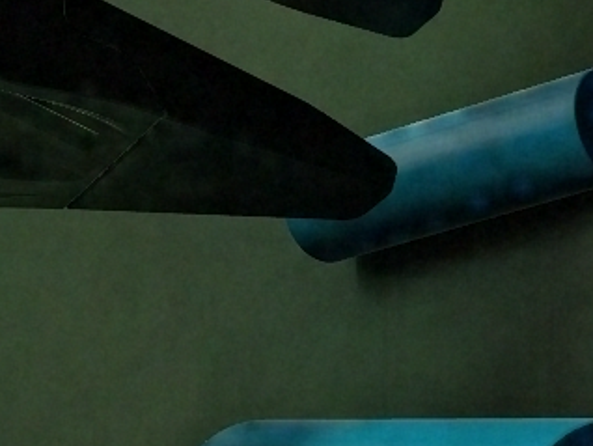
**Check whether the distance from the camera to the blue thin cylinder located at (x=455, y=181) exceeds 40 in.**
no

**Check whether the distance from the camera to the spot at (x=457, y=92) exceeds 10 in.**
yes

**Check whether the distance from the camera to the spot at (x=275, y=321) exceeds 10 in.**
yes

